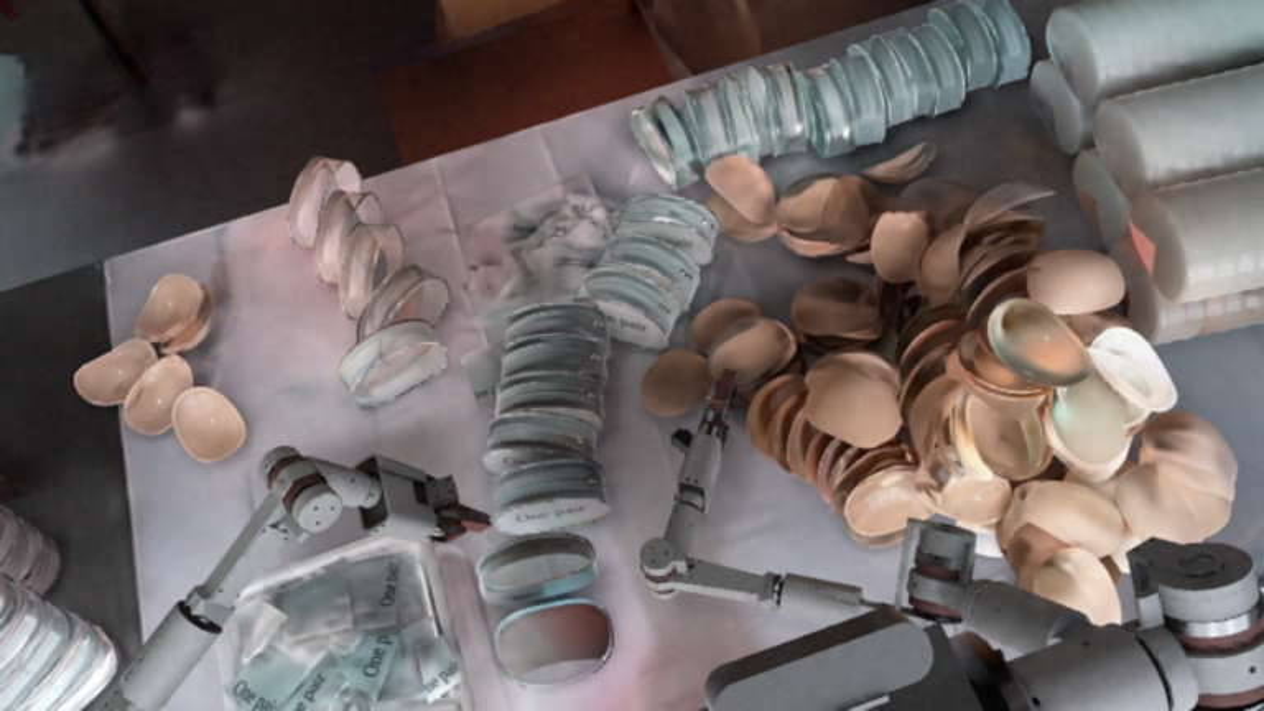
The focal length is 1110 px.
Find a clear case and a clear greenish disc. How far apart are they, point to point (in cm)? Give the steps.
Clear case: at (570, 636), depth ≈ 153.9 cm
Clear greenish disc: at (891, 78), depth ≈ 184.7 cm
Gap in the image plane ≈ 99.3 cm
Depth gap = 184.7 - 153.9 = 30.8 cm
Straight-line distance = √(gap in the image plane² + depth gap²) = √(99.3² + 30.8²) = 104.0 cm
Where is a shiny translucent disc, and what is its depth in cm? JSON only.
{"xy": [18, 626], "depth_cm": 137.9}
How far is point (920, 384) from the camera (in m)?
1.56
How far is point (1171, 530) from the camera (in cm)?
147.3
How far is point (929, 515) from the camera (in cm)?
154.7
